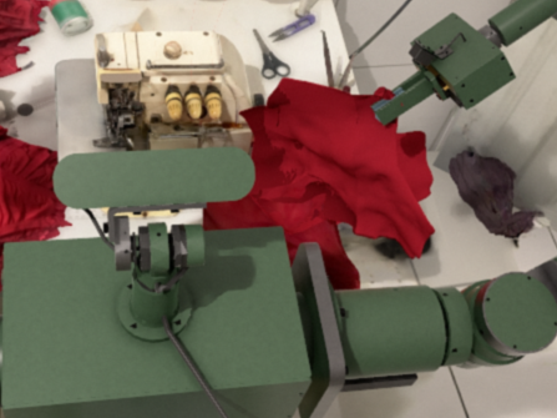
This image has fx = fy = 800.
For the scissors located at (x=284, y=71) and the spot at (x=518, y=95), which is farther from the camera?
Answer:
Looks like the spot at (x=518, y=95).
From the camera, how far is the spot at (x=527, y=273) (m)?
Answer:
Its depth is about 0.85 m.
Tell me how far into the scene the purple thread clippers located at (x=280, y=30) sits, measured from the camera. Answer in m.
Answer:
I'd estimate 1.53 m.
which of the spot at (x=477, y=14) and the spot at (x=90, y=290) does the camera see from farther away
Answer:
The spot at (x=477, y=14) is further away.
